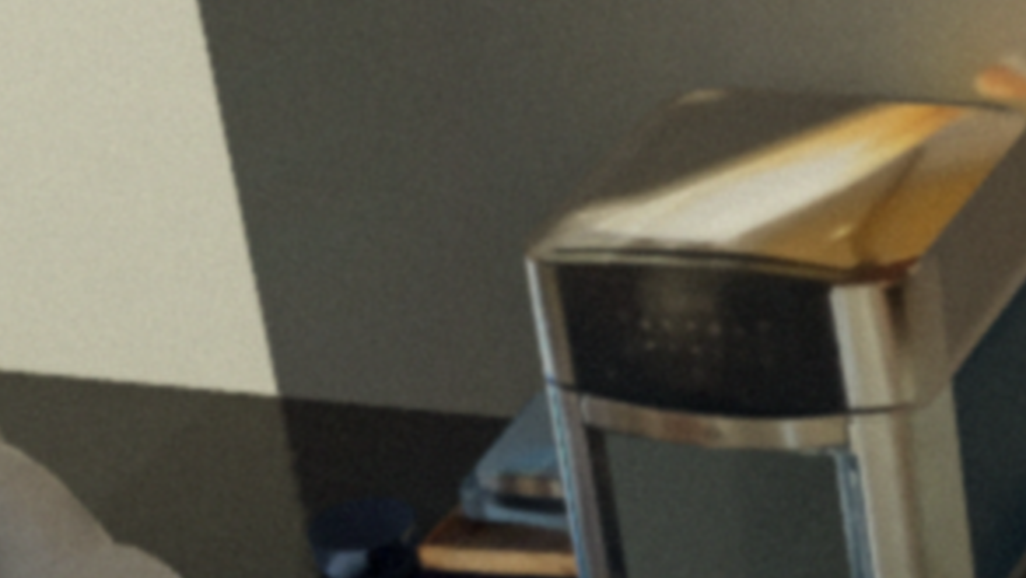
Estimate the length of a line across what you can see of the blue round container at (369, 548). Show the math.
Physical size ≈ 9.8 cm
Edges: (308, 541), (419, 541)
Size in pixels = 419 − 308 = 111 px
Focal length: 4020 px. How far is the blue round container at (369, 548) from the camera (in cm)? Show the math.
Depth = focal length × physical size / size in pixels = 4020 × 9.8 / 111 = 354.9 cm
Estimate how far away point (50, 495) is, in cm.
290.4
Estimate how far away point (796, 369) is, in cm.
304.6
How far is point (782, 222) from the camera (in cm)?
307.4
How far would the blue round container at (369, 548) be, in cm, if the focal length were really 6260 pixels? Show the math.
Depth = focal length × physical size / size in pixels = 6260 × 9.8 / 111 = 552.7 cm
